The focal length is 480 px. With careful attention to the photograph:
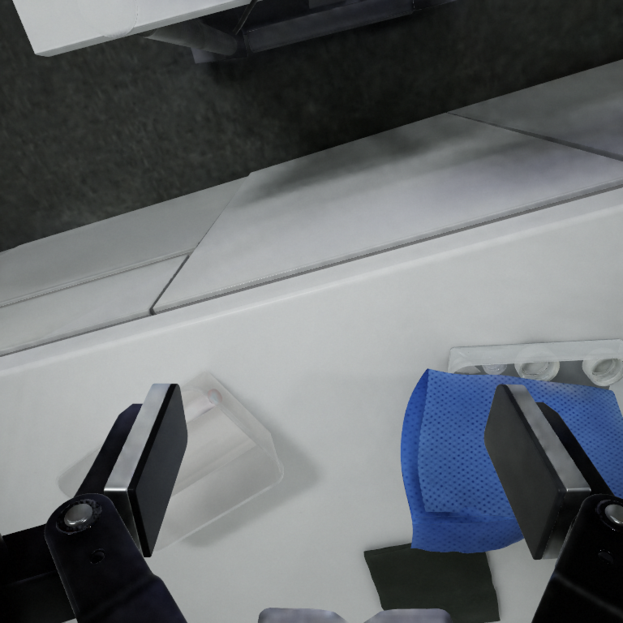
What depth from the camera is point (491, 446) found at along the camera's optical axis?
13.0 cm

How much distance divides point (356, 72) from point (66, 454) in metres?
1.010

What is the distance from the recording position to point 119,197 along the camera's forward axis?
1.246 meters

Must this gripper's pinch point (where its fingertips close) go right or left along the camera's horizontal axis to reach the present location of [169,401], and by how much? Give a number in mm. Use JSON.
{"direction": "left", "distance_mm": 42}

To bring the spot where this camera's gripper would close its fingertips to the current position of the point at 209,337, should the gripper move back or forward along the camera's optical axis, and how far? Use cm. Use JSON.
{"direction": "forward", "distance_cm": 25.0}

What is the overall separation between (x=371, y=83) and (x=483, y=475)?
3.323ft

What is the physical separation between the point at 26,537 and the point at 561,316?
38.7 centimetres

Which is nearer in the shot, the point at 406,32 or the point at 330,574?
the point at 330,574

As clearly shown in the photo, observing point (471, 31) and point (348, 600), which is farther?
point (471, 31)

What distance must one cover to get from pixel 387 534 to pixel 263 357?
0.241 meters

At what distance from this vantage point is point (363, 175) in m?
0.703

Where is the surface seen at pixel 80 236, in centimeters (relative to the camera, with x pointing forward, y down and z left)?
(101.3, -15.8, 48.5)

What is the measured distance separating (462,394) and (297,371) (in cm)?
13.5

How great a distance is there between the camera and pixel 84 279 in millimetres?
656

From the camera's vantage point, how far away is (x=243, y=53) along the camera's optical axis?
102.8 centimetres

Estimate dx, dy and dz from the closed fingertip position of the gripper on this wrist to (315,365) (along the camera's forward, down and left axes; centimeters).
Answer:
(26.0, 2.5, 0.3)

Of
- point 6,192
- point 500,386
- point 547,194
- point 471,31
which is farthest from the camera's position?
point 6,192

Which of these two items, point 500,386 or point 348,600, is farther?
point 348,600

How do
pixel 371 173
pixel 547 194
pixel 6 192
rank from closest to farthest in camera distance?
pixel 547 194 → pixel 371 173 → pixel 6 192

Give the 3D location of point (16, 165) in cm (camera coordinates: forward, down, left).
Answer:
(121.5, -36.7, 74.4)

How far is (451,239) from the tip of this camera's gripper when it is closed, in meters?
0.269

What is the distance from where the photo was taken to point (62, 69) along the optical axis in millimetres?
1118

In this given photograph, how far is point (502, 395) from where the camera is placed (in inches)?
4.87

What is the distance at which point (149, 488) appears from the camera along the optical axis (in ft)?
0.341

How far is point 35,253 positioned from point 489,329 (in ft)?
3.071

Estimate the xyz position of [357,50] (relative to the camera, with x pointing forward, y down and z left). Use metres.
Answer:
(1.093, -0.592, -0.104)

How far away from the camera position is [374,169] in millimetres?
722
